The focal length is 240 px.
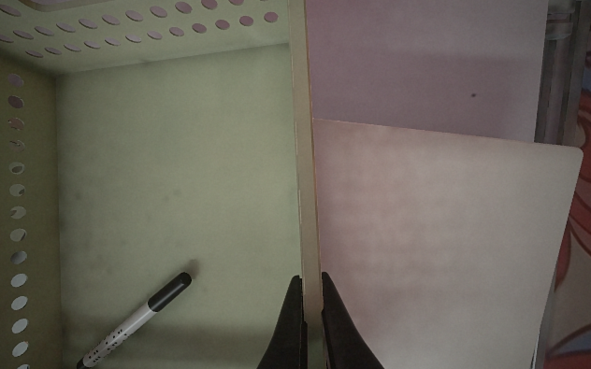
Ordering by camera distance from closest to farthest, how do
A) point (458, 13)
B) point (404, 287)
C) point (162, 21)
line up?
point (162, 21)
point (404, 287)
point (458, 13)

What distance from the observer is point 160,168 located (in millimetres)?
172

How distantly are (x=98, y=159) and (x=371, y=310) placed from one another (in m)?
0.226

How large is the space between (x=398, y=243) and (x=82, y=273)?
0.750ft

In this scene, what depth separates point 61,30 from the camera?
0.142 meters

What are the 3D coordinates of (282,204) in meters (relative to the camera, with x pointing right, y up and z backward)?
(-0.008, -0.013, -0.159)

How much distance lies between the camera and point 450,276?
160 mm

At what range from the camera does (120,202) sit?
0.578 ft

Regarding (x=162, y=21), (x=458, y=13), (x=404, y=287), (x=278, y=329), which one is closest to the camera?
(x=278, y=329)

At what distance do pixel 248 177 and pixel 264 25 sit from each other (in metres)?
0.093

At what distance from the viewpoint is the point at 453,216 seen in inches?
6.18

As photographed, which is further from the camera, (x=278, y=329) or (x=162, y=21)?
(x=162, y=21)

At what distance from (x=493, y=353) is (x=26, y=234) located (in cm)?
32.2

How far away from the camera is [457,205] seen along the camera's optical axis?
15.6 centimetres

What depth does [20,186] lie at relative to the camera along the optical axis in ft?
0.813

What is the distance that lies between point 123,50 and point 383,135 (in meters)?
0.182

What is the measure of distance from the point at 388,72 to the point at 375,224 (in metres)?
0.158

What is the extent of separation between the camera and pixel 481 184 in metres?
0.153

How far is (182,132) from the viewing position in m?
0.170

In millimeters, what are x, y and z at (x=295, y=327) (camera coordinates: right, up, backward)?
(0, -41, -69)

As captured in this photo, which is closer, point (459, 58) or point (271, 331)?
point (271, 331)

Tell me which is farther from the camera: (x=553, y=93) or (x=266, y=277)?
(x=553, y=93)

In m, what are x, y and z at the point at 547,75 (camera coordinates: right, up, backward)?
(0.250, 0.108, -0.239)
